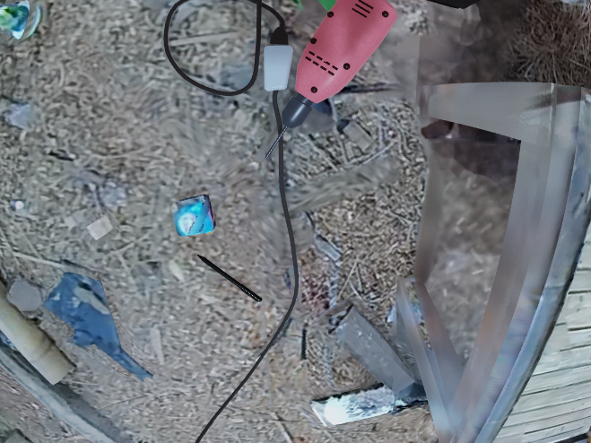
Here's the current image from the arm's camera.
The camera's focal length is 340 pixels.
closest to cam between the thick pole at <51, 364> and the bright blue block at <199, 212>? bright blue block
Which is farther from the spot the photo was taken from, the point at <212, 209> or the red power drill at <351, 44>? point at <212, 209>
Which lies at a shorter distance from the camera: the point at <174, 61> or the point at <105, 297>? point at <174, 61>
Let me know the depth of the point at <307, 48>. Use millimeters. Digits only. 382
How much distance separates the camera from the point at <355, 356>? Use millimeters. Digits only. 560
Are the camera and the point at <74, 310> separated by more than 900 mm? Answer yes or no. no
Compute the depth of the point at <267, 59> in camera coordinates. Use millimeters. Digits only. 413
